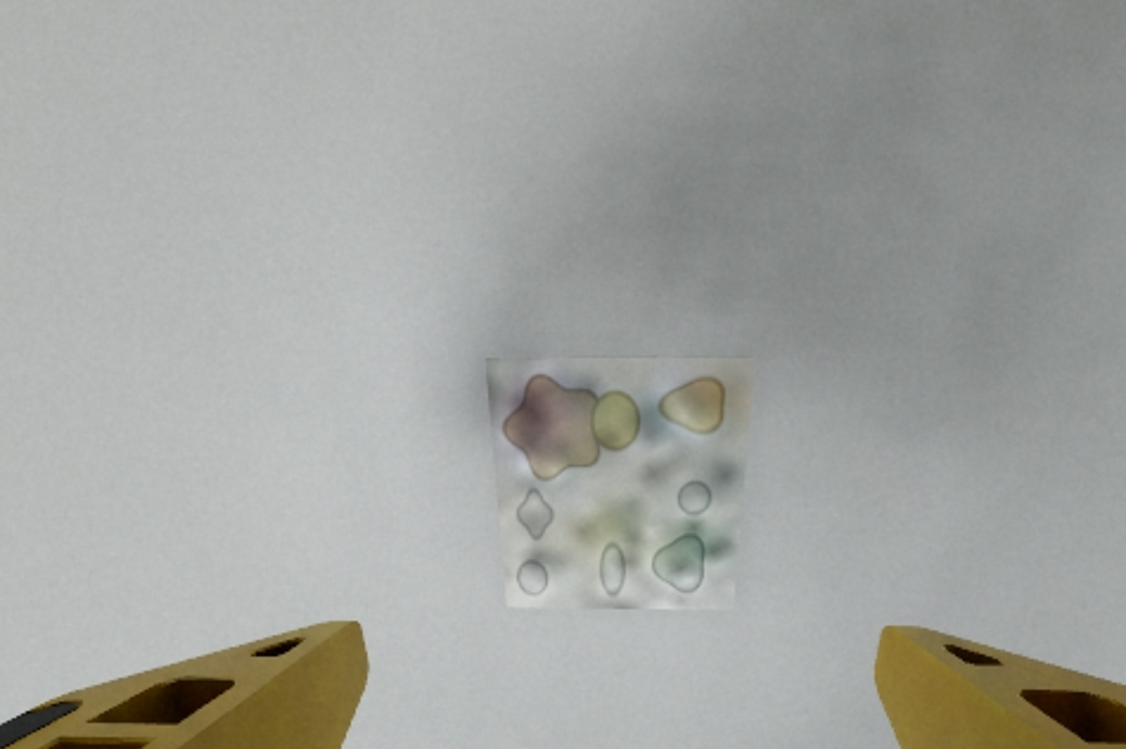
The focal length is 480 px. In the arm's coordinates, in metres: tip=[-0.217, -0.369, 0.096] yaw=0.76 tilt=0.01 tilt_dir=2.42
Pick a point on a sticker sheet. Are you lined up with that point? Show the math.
Sticker sheet: at (638, 477)
Going straight down, the gripper lands at: (613, 499)
Error right in the image ≈ 0.008 m
Error up in the image ≈ 0.007 m
Image right, in the arm's axes = (cos(yaw), sin(yaw)) = (cos(0.76), sin(0.76)) = (0.725, 0.689)
Image up, in the arm's axes = (-sin(yaw), cos(yaw)) = (-0.689, 0.725)
Move = error right * image right + error up * image up = 0.008 * (0.725, 0.689) + 0.007 * (-0.689, 0.725) = (0.001, 0.011) m
New position = tip + move = (-0.217, -0.369) + (0.001, 0.011) = (-0.216, -0.358) m
Length of the move = sqrt(0.001^2 + 0.011^2) = 0.011 m
Lined up (within 0.02 m)? 0.011 < 0.02, so yes
